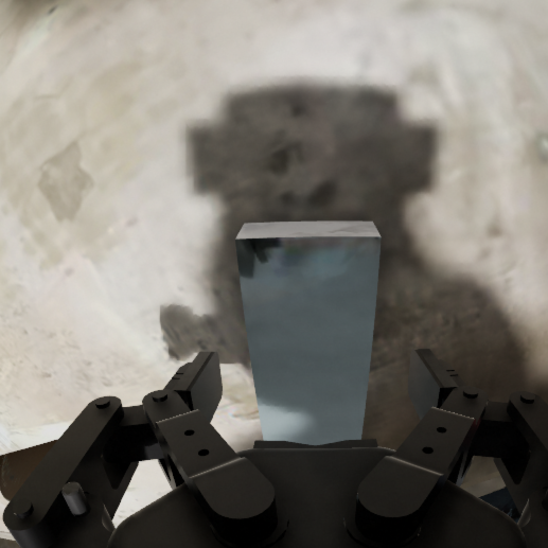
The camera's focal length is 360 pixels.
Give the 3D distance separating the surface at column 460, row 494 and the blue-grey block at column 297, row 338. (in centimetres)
Around 9.2 centimetres, point to point.
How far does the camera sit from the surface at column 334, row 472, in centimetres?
Approximately 6.9 centimetres.
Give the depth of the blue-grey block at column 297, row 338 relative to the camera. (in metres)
The depth is 0.142 metres.
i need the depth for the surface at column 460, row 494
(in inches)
About 2.2 inches from the camera.
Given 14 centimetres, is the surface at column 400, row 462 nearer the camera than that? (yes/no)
yes
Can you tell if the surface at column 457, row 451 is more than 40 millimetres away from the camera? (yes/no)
yes
